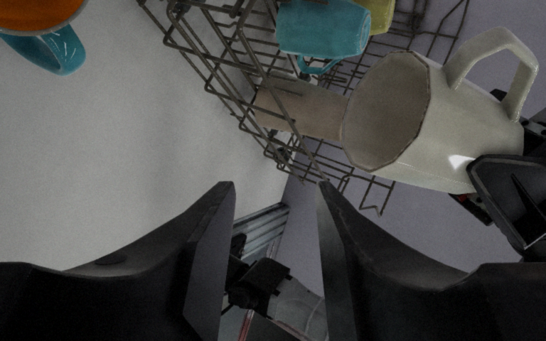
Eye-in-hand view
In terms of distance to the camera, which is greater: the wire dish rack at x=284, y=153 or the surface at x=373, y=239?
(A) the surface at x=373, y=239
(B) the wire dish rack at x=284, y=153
B
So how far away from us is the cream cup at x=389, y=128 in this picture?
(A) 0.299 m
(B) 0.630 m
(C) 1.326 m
A
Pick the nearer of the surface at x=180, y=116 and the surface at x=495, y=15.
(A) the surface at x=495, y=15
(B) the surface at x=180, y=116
B
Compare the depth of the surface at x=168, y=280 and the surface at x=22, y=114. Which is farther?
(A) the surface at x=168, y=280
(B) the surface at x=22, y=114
B
